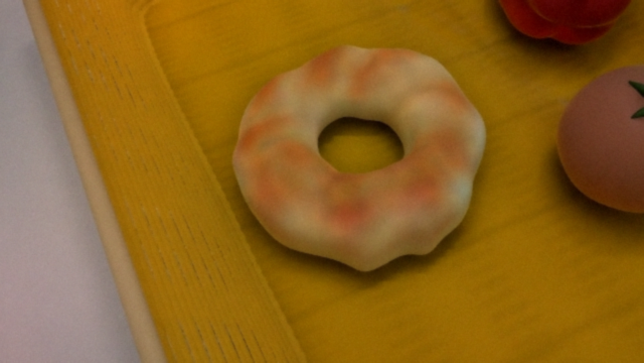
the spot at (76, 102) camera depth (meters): 0.198
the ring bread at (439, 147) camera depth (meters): 0.215
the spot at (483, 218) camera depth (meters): 0.226
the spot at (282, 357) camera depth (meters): 0.194
